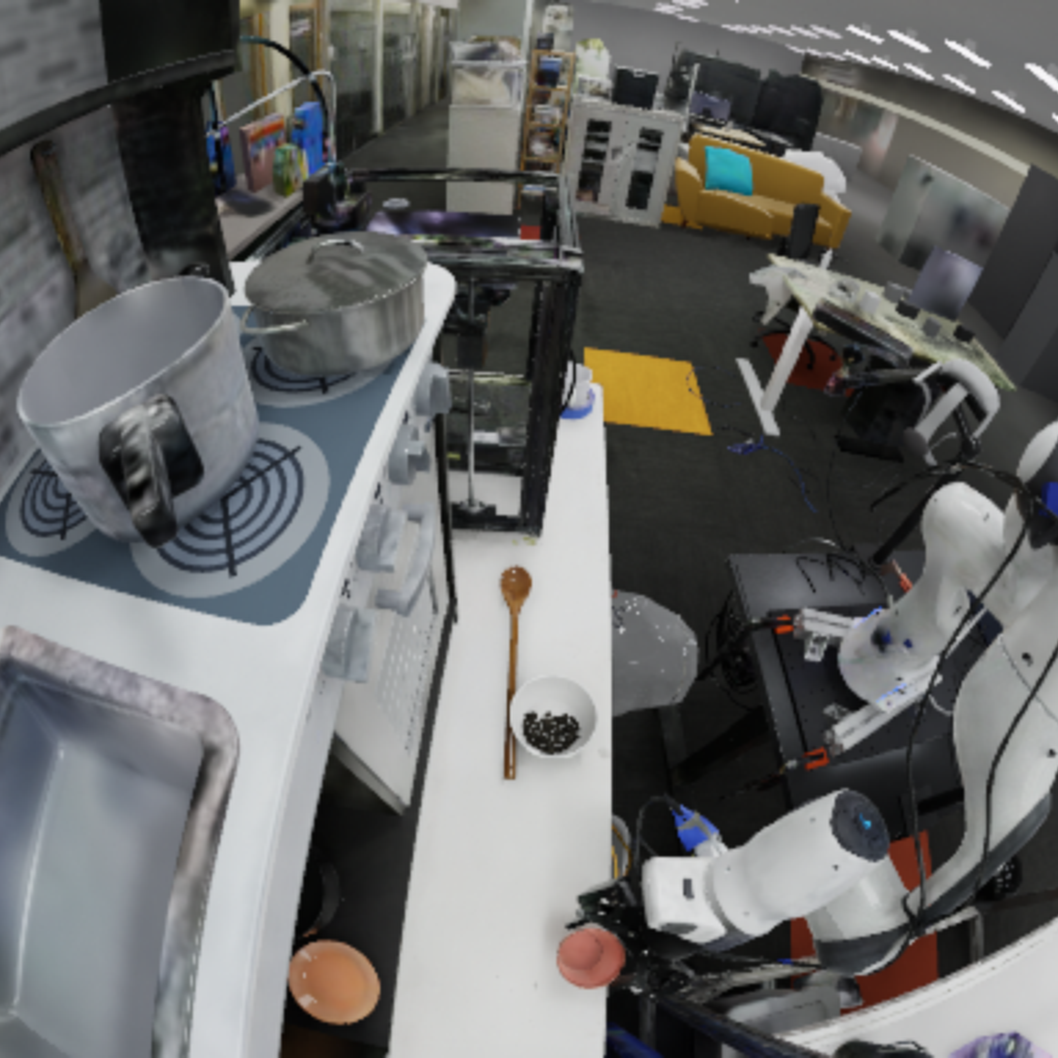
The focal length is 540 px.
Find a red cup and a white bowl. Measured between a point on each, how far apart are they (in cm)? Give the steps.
Red cup: at (599, 965), depth ≈ 49.5 cm
White bowl: at (563, 695), depth ≈ 72.1 cm
Difference in the image plane ≈ 29.7 cm
Depth difference = 72.1 − 49.5 = 22.6 cm
Straight-line distance = √(difference in the image plane² + depth difference²) = √(29.7² + 22.6²) = 37.3 cm
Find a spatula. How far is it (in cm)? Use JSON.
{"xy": [97, 296], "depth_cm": 27.5}
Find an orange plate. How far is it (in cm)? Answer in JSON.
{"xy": [354, 987], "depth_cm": 40.1}
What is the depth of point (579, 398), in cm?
107.4
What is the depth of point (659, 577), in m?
1.943
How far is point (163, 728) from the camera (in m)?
0.174
